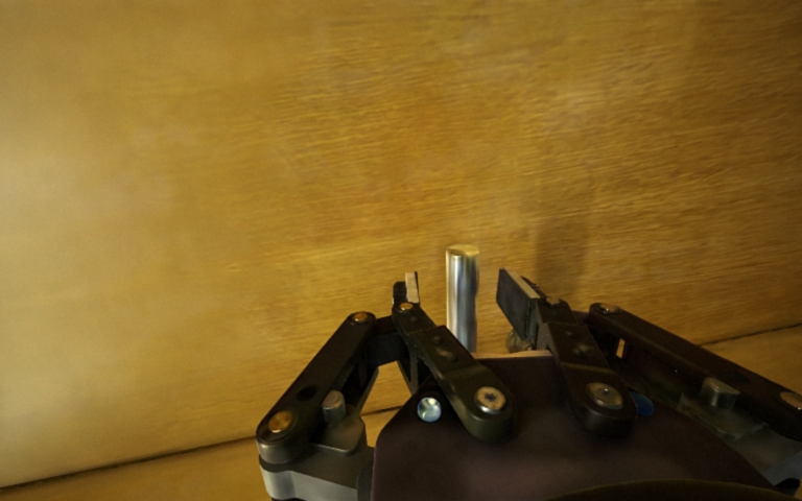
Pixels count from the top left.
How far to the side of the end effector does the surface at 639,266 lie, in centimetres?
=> Right: 16.5cm.
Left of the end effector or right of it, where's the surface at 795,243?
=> Right.
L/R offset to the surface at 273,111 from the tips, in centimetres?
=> Left: 10.3cm.
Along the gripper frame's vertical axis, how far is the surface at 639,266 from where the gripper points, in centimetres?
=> Down: 1.8cm.
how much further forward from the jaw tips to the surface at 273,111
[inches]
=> 1.2in.
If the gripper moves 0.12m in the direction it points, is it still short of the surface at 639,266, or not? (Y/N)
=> N.
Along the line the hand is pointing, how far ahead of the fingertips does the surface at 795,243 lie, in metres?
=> 0.088m.
